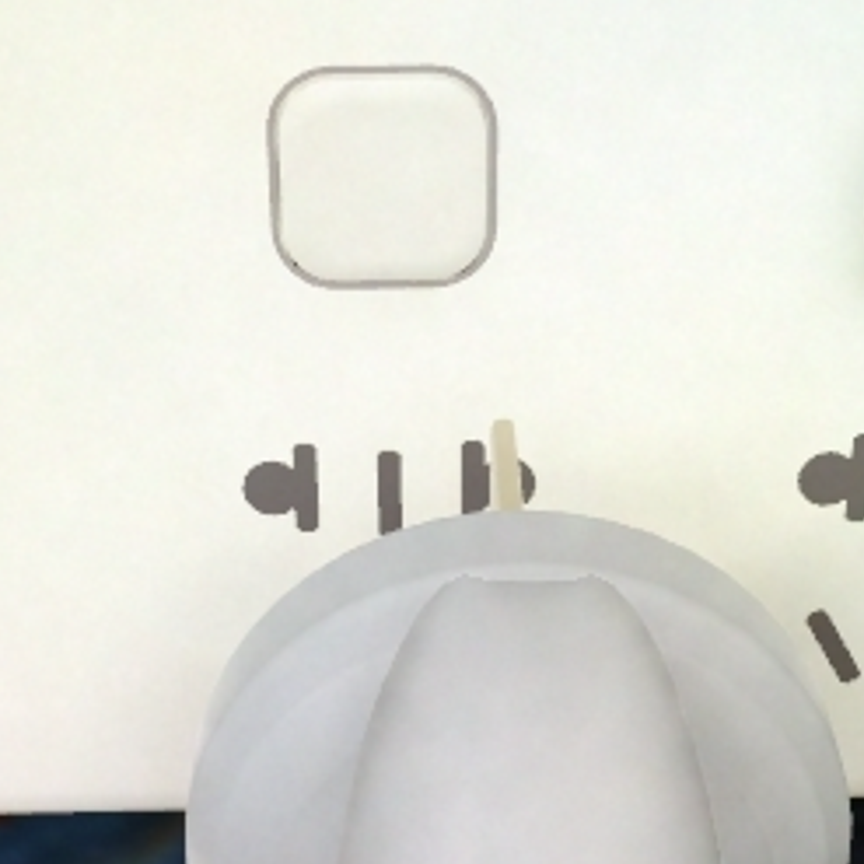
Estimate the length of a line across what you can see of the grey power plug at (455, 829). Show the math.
True span ≈ 3.5 cm
Edge pixels: (185, 829), (849, 829)
Apparent span = 849 − 185 = 664 px
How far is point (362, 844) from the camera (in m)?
0.085
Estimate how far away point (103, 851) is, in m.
0.189
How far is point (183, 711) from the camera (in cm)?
14.7
